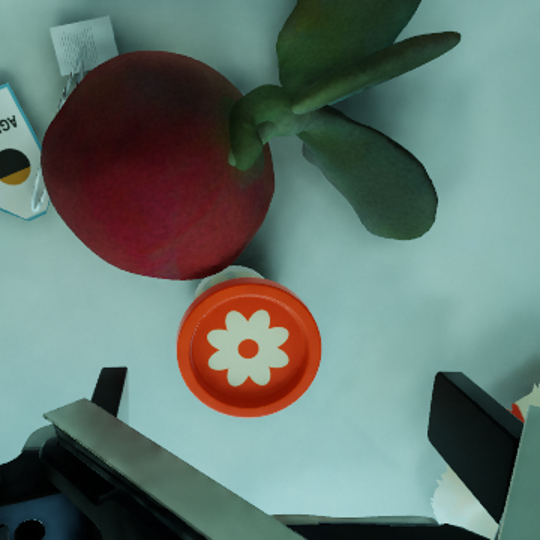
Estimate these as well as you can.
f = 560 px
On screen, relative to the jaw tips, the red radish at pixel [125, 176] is higher.
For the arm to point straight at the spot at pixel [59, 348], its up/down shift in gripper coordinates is 2.4cm down.
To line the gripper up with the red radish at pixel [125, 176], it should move 4.4cm to the left and 6.0cm up.
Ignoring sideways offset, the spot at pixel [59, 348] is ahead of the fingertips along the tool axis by 8.5cm.
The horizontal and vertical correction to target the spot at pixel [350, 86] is 2.4cm to the right and 8.6cm up.
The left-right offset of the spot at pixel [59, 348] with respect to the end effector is 8.3cm to the left.
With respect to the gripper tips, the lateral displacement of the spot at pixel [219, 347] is 1.4cm to the left.
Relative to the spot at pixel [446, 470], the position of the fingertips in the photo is higher.
